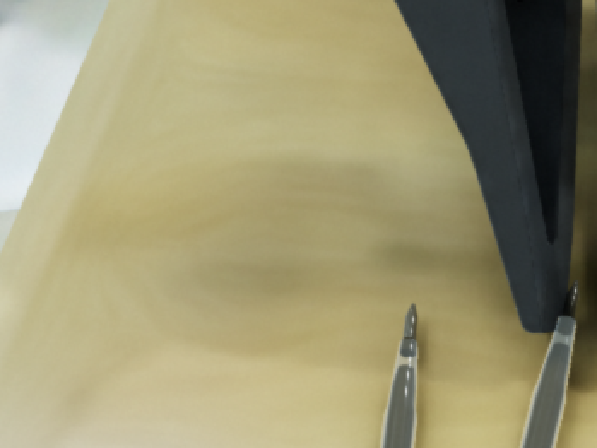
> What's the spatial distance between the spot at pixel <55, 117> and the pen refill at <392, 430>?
approx 35.8 inches
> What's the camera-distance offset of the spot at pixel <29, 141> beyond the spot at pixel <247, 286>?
The spot at pixel <29, 141> is farther by 33.7 inches.
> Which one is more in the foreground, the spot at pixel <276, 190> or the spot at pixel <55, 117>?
The spot at pixel <276, 190>.
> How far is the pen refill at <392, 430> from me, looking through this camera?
That's 21.5 inches.
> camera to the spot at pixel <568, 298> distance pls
About 21.9 inches.
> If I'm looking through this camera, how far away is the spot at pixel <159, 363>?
Somewhere near 22.7 inches.
